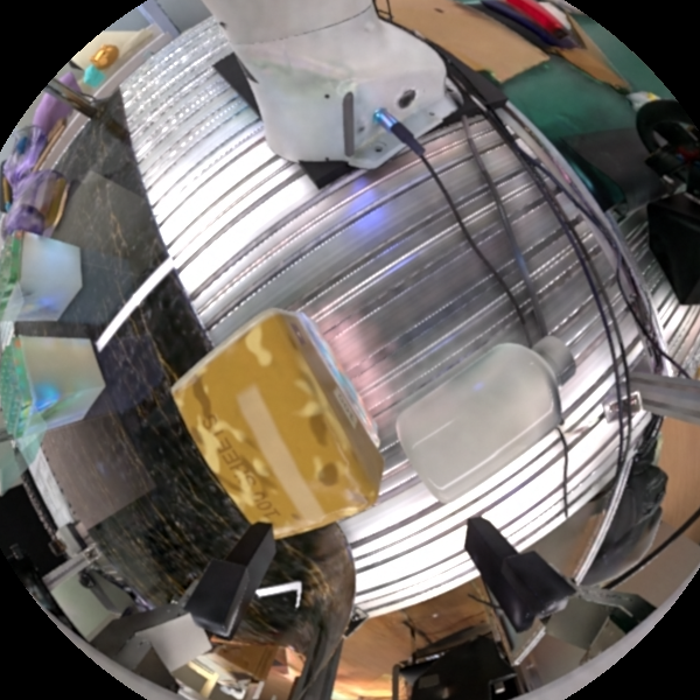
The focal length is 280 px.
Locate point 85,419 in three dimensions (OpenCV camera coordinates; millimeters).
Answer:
(-426, 111, 300)

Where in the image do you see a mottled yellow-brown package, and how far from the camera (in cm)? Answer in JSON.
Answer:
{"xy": [247, 397], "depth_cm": 13.5}

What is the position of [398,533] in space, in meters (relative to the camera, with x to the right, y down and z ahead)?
(0.050, 0.194, 0.249)

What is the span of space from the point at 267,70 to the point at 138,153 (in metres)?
0.34

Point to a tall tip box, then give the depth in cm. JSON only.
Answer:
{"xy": [61, 270], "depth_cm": 24.8}

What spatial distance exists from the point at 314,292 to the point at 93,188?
48.4cm

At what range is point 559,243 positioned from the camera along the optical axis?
0.22 metres

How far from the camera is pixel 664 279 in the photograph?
230 millimetres

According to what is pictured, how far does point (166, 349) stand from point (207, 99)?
371 millimetres

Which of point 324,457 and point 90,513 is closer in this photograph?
point 324,457

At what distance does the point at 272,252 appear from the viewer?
25.6 centimetres

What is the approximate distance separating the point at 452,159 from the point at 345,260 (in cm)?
15.9

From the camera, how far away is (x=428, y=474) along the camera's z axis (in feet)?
0.55

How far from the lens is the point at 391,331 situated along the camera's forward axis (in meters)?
0.24

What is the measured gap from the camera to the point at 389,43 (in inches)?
4.77

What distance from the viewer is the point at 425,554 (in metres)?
0.25

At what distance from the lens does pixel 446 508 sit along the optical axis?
0.795ft

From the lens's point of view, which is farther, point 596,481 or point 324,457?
point 596,481

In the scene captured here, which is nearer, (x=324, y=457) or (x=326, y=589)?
(x=324, y=457)
